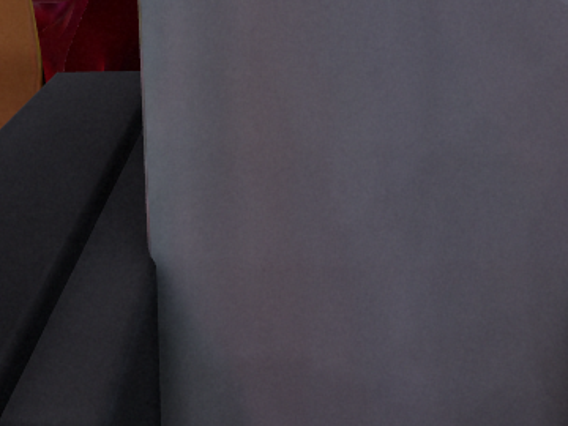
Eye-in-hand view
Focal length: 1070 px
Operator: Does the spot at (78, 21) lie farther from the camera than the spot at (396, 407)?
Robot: yes
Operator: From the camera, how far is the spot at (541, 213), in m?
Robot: Maybe 0.039 m.
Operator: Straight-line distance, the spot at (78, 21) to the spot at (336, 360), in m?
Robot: It comes to 0.274 m.
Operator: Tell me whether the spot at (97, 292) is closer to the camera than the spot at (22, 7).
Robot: yes
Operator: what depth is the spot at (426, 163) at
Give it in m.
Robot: It's about 0.039 m away.
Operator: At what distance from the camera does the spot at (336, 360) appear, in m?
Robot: Close to 0.040 m.
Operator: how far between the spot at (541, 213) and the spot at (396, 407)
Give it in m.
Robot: Estimated: 0.009 m.
